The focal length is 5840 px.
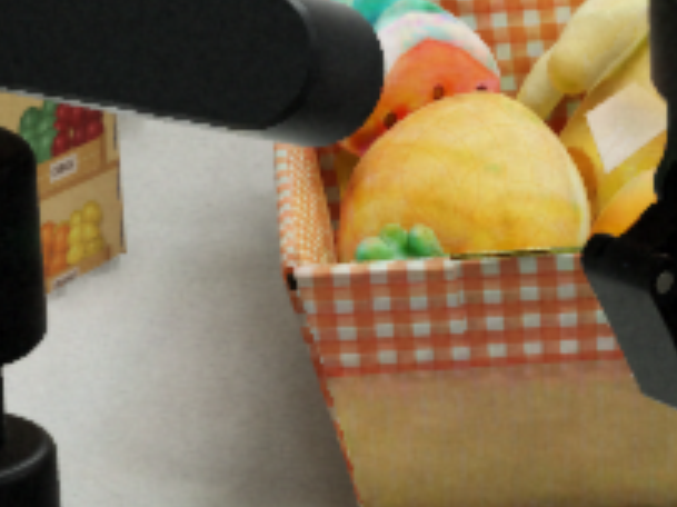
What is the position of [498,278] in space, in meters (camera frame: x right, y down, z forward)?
(0.046, 0.007, 1.692)

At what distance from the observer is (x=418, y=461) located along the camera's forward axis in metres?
1.734

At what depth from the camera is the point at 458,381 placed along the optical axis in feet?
5.630

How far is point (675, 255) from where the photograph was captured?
1.529 meters

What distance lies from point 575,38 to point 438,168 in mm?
109

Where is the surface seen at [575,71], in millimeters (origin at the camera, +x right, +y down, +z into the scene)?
(76, -58, 1866)

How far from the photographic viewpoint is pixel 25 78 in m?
1.139

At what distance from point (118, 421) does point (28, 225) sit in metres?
0.659

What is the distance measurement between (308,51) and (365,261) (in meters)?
0.628

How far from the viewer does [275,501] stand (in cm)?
176.9

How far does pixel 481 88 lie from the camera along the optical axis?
6.147 feet

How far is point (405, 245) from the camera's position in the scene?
5.733 feet

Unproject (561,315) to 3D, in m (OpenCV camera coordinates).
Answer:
(0.065, 0.018, 1.702)

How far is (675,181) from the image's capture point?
1540 millimetres

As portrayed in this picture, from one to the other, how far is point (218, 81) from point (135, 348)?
0.755m

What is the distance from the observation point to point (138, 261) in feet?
6.354
